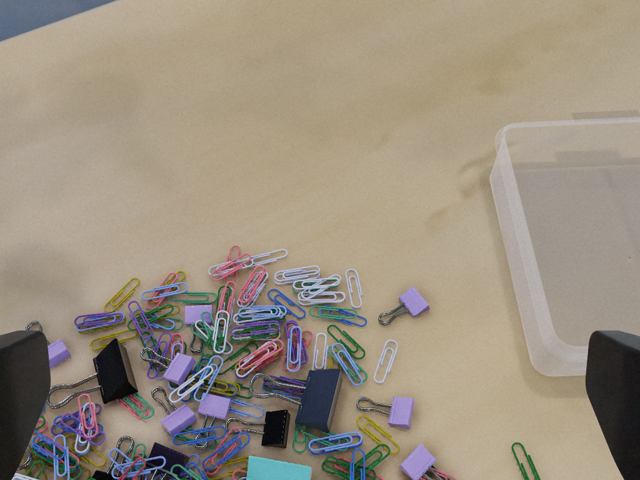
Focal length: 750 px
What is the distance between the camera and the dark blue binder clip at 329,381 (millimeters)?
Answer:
404
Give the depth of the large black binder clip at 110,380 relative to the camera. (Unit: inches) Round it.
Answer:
16
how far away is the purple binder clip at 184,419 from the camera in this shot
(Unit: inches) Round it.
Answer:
16
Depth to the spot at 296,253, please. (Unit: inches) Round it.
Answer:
19
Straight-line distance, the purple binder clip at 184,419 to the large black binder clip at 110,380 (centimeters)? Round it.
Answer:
5
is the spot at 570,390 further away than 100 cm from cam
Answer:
No
